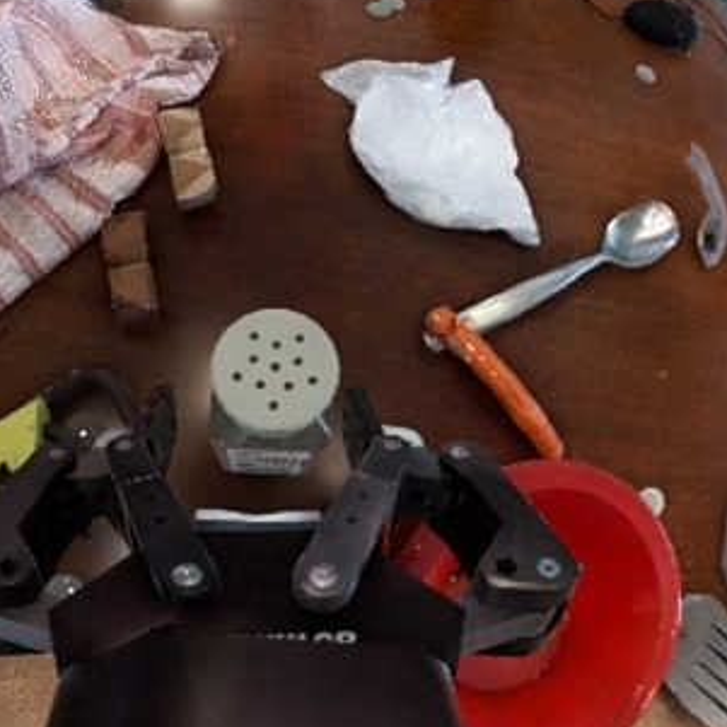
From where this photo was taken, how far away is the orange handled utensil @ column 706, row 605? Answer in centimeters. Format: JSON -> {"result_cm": 26.2}
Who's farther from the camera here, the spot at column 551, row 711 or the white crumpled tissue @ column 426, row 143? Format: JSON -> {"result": "white crumpled tissue @ column 426, row 143"}
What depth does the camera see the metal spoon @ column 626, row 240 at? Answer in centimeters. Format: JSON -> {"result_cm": 33.2}
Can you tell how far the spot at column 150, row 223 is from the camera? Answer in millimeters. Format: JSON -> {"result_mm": 279}
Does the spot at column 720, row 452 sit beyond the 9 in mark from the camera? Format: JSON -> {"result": true}
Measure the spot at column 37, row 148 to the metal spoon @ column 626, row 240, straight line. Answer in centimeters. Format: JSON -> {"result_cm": 38.3}
